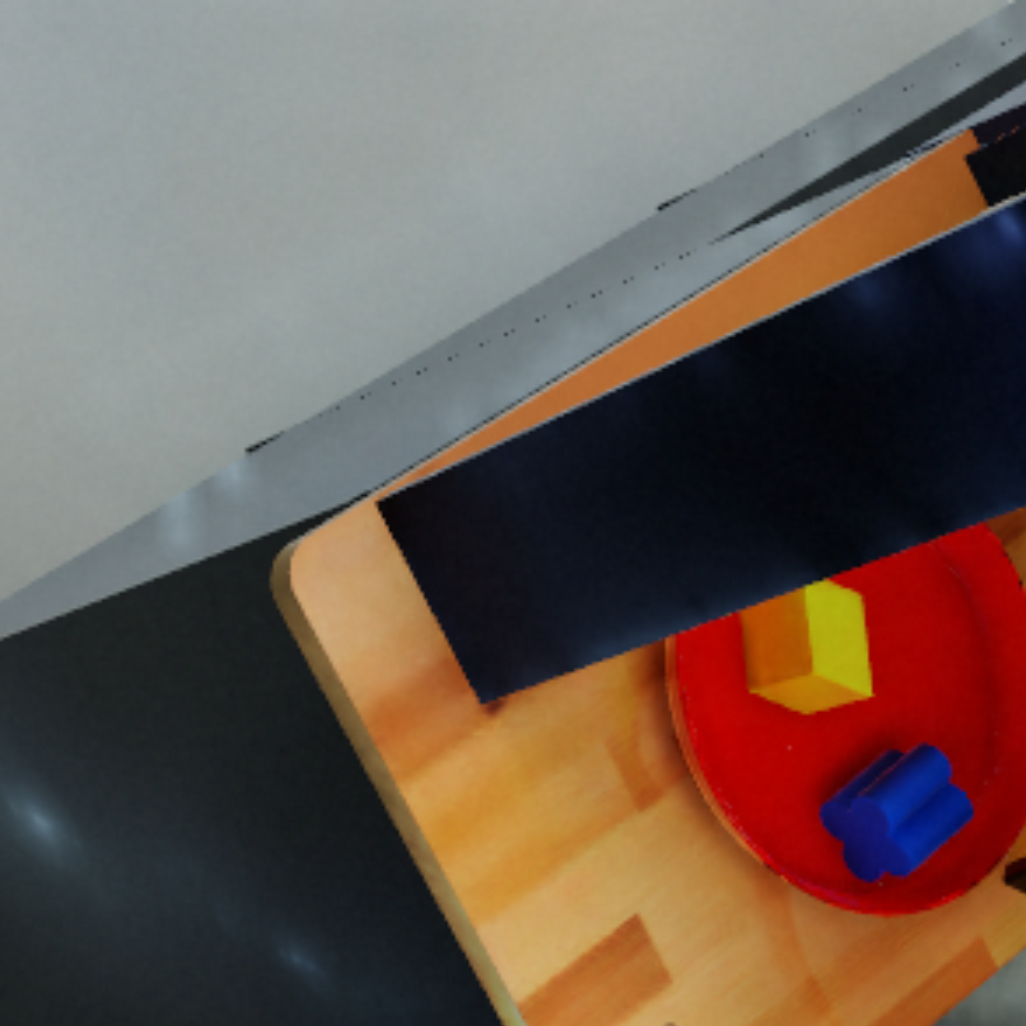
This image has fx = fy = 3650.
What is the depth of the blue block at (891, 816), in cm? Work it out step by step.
Real size ≈ 5.2 cm
Opposite edges: (844, 856), (951, 767)
Apparent size = sqrt((951 - 844)^2 + (856 - 767)^2) = 139 px
Depth = focal length * real size / apparent size = 3650 * 5.2 / 139 = 136.5 cm
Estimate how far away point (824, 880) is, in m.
1.379
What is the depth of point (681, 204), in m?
1.998
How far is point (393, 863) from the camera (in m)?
1.404
